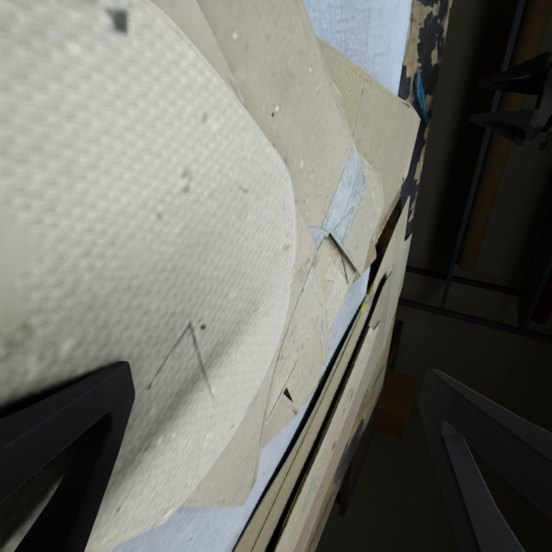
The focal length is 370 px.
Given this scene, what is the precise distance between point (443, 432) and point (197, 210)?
0.317 feet

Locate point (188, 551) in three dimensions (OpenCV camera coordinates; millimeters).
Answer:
(-55, 173, 231)

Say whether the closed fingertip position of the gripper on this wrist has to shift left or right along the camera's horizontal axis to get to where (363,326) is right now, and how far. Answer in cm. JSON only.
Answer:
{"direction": "right", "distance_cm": 11.6}

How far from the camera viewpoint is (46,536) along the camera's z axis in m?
0.08

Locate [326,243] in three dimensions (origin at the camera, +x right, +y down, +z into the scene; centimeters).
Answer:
(3.8, -2.4, 27.6)

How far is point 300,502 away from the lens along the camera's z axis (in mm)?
392

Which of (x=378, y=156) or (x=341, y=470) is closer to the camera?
(x=378, y=156)

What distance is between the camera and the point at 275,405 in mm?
245

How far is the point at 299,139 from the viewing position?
182mm

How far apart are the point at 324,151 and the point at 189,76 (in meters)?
0.12

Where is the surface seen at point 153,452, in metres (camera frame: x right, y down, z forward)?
(-0.046, 0.066, 0.138)

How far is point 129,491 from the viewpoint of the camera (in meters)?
0.13

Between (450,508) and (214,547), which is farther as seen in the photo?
(214,547)

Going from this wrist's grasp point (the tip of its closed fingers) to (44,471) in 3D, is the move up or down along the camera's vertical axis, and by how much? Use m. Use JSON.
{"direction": "down", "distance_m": 0.020}

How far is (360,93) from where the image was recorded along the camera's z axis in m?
0.26

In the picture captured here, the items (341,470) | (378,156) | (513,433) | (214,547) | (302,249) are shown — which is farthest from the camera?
(341,470)

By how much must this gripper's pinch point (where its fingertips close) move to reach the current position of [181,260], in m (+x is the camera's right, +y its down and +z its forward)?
(-0.031, -0.037, 0.007)

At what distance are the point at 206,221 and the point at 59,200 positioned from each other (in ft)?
0.16

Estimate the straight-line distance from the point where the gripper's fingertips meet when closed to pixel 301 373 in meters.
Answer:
0.19

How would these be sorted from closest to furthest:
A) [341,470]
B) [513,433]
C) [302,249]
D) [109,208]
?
[513,433], [109,208], [302,249], [341,470]

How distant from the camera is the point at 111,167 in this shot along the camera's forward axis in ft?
0.29

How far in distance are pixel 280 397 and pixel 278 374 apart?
0.95 inches

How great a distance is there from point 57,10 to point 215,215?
0.07 metres

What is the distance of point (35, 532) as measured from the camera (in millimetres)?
84

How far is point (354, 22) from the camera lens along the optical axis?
0.25m

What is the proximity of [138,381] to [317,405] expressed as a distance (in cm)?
30.2

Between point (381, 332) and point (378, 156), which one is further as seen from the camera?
point (381, 332)
